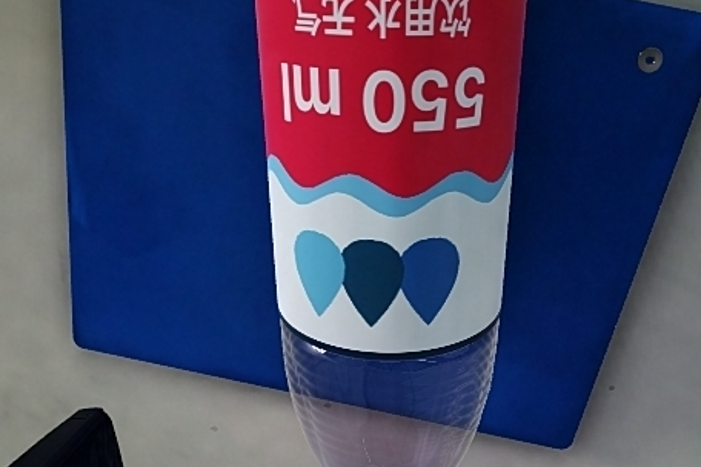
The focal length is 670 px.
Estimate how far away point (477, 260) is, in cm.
16.1
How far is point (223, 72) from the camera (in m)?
0.201
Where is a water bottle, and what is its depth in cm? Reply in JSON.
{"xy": [375, 412], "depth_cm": 17.1}
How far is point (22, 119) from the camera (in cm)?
23.3
